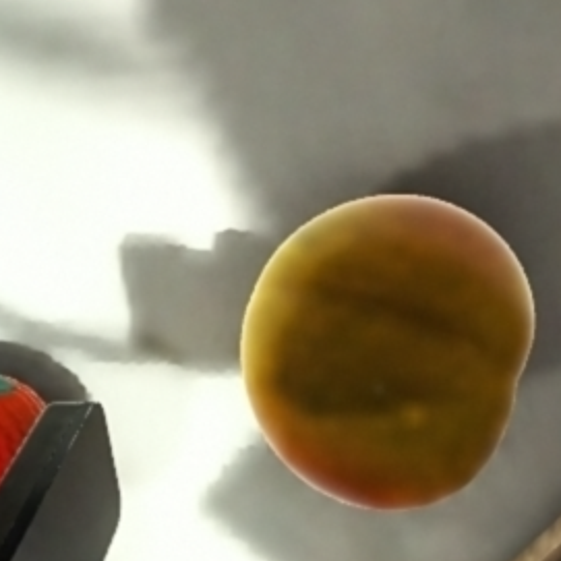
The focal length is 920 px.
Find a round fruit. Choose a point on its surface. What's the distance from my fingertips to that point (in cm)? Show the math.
Where the fingertips would meet: pixel (395, 401), depth ≈ 14.7 cm
Round fruit: pixel (390, 292), depth ≈ 15.5 cm
Ahead = object depth − fingertip depth = 15.5 − 14.7 = 0.8 cm
Right of the fingertips ≈ -0.1 cm
Down from the fingertips ≈ -1.8 cm
Straight-line distance = √(ahead² + right² + down²) = √(0.8² + (-0.1)² + (-1.8)²) = 2.0 cm
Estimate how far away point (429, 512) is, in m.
0.243
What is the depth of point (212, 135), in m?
0.192
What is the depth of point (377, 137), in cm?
19.2
